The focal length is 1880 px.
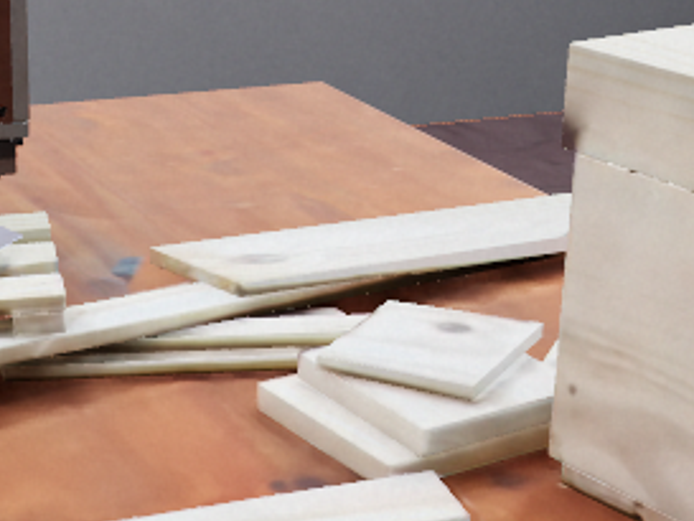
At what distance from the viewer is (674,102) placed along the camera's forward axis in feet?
2.693

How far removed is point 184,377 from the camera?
102.4 centimetres

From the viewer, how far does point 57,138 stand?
4.826ft

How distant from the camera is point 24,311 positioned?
0.986m

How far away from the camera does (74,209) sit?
1.300 meters

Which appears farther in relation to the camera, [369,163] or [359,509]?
[369,163]

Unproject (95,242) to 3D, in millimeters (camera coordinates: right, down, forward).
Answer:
(-166, -12, 1234)

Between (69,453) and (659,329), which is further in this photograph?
(69,453)

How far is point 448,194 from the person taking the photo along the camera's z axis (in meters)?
1.373

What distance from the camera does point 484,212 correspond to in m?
1.272

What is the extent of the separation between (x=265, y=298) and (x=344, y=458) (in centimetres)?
17.0

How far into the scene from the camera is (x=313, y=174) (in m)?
1.408

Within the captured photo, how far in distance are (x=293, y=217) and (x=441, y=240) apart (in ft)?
0.504

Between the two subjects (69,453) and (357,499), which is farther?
(69,453)

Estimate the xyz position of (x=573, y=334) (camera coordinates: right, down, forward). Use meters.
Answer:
(0.107, 0.035, 0.893)

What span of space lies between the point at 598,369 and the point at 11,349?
0.990 feet

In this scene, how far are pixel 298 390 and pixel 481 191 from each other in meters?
0.443

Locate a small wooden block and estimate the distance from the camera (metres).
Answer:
(415, 344), 0.980 metres
